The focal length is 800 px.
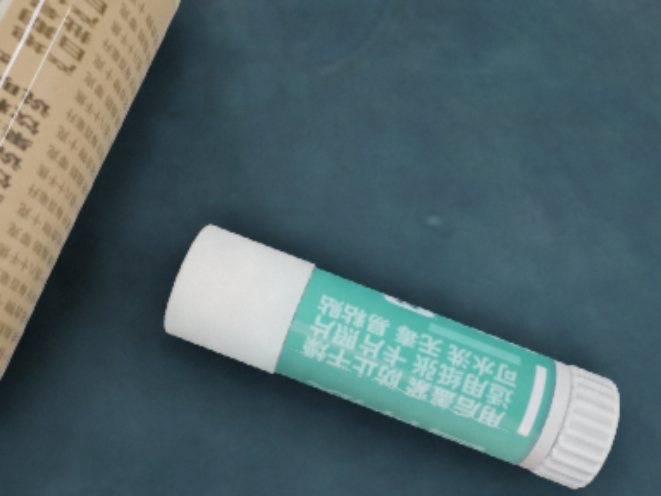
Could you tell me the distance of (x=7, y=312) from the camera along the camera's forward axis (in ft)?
0.478

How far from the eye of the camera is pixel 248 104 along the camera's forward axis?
0.662ft

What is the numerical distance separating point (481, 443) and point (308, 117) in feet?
0.295

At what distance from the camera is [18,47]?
14.0 cm

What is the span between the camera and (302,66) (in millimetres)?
207

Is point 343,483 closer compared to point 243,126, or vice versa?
point 343,483

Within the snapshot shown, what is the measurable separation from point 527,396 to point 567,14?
0.373ft

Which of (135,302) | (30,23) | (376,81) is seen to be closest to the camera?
(30,23)

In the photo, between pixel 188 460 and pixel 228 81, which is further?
pixel 228 81

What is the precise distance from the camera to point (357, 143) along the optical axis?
0.201 m

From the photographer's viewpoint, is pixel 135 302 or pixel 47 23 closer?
pixel 47 23

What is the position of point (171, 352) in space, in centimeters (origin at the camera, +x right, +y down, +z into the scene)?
(-3.6, 2.4, 18.1)

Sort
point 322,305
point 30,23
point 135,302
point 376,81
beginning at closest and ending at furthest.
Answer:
point 30,23 < point 322,305 < point 135,302 < point 376,81

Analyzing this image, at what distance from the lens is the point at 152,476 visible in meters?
0.173

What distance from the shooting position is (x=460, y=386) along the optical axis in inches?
6.31

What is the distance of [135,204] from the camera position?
0.191 meters

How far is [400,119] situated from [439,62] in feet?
0.067

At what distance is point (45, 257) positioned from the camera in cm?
15.4

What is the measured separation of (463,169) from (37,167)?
104 millimetres

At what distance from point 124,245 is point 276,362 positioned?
0.050 m

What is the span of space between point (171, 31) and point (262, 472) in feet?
0.367

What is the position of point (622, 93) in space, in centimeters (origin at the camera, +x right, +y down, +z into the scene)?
(7.8, -4.1, 21.3)

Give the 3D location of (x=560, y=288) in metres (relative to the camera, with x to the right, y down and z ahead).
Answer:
(0.056, 0.010, 0.195)
